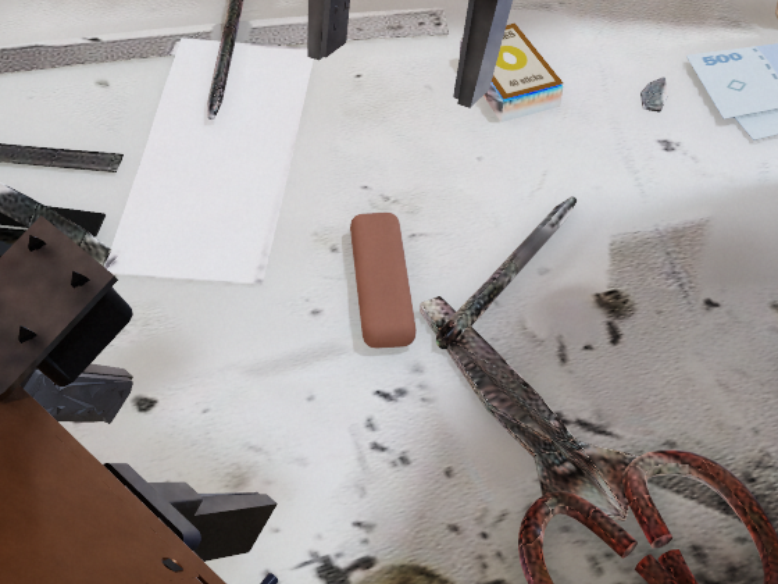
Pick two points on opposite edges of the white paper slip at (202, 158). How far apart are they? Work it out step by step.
Actual size ≈ 8.0 cm
Edges: (146, 145), (287, 178)
Apparent size = √((287 - 146)² + (178 - 145)²) = 145 px
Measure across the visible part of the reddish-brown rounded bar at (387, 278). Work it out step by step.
Actual size ≈ 2.4 cm
Edges: (355, 283), (408, 276)
Apparent size = √((408 - 355)² + (283 - 276)²) = 53 px
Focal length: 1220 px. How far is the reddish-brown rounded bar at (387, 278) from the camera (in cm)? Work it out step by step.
Distance from the camera = focal length × actual size / apparent size = 1220 × 2.4 / 53 = 55.2 cm
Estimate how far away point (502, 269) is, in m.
0.565
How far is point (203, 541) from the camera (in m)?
0.303
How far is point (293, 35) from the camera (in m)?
0.709
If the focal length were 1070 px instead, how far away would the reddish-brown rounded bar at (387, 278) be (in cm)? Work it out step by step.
Distance from the camera = focal length × actual size / apparent size = 1070 × 2.4 / 53 = 48.5 cm
